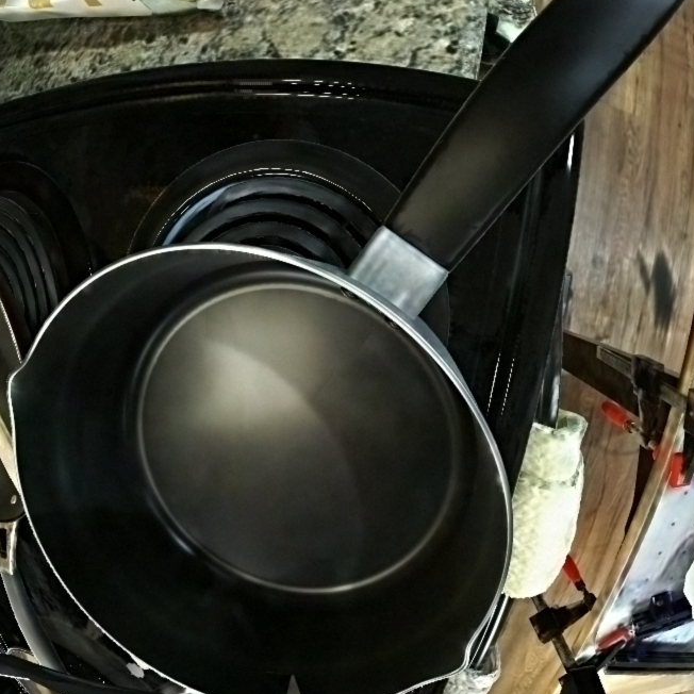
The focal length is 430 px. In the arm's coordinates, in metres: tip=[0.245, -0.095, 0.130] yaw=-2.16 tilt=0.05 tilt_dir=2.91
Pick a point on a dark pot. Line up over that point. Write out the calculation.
Dark pot: at (237, 473)
Spot straight below the gripper: (414, 475)
Offset right in the picture ≈ -0.097 m
Offset up in the picture ≈ -0.001 m
Picture right, in the arm's axes = (cos(yaw), sin(yaw)) = (cos(-2.16), sin(-2.16)) = (-0.556, -0.831)
Picture up, in the arm's axes = (-sin(yaw), cos(yaw)) = (0.831, -0.556)
Move = offset right * picture right + offset up * picture up = -0.097 * (-0.556, -0.831) + (-0.001) * (0.831, -0.556) = (0.053, 0.081) m
Goal = tip + move = (0.245, -0.095) + (0.053, 0.081) = (0.298, -0.014) m
Length of the move = sqrt(0.053^2 + 0.081^2) = 0.097 m
Lined up to begin with (within 0.02 m)? 0.097 >= 0.02, so no
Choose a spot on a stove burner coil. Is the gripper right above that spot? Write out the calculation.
Stove burner coil: at (276, 205)
Spot straight below the gripper: (414, 475)
Offset right in the picture ≈ -0.068 m
Offset up in the picture ≈ 0.138 m
Picture right, in the arm's axes = (cos(yaw), sin(yaw)) = (cos(-2.16), sin(-2.16)) = (-0.556, -0.831)
Picture up, in the arm's axes = (-sin(yaw), cos(yaw)) = (0.831, -0.556)
Move = offset right * picture right + offset up * picture up = -0.068 * (-0.556, -0.831) + 0.138 * (0.831, -0.556) = (0.152, -0.020) m
Goal = tip + move = (0.245, -0.095) + (0.152, -0.020) = (0.397, -0.115) m
Length of the move = sqrt(0.152^2 + (-0.020)^2) = 0.153 m
Lined up (within 0.02 m)? 0.153 >= 0.02, so no
